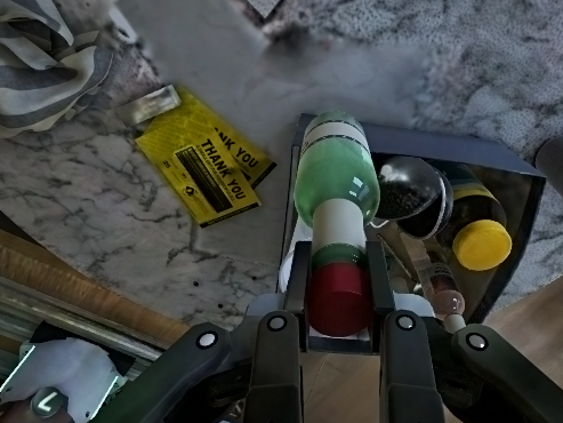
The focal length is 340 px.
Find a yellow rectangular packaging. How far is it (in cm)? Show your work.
Location: (206, 162)
Edge pixels: (168, 123), (227, 218)
Apparent span = √((227 - 168)² + (218 - 123)²) = 112 px
Physical span ≈ 15.2 cm
Depth = focal length × physical span / apparent span = 340 × 15.2 / 112 = 46.1 cm
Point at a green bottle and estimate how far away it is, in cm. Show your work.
Location: (329, 178)
Edge pixels: (293, 194), (380, 190)
Apparent span = √((380 - 293)² + (194 - 190)²) = 87 px
Physical span ≈ 4.6 cm
Depth = focal length × physical span / apparent span = 340 × 4.6 / 87 = 18.0 cm
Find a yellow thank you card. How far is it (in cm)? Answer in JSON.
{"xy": [243, 153], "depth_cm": 45.9}
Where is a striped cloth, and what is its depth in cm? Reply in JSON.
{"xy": [3, 25], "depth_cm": 33.0}
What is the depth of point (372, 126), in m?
0.429
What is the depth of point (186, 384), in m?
0.084
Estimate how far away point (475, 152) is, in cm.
38.9
